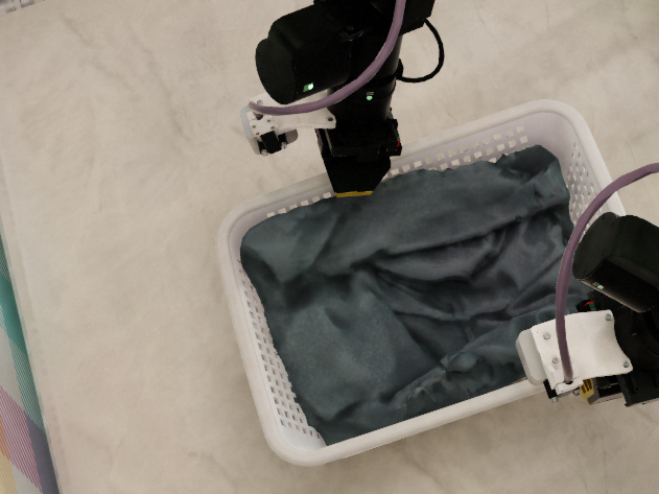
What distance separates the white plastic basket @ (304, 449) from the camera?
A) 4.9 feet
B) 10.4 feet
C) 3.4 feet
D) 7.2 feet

A)

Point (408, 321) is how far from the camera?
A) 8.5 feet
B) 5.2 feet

B)

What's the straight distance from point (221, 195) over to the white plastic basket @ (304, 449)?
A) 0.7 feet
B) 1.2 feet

B)

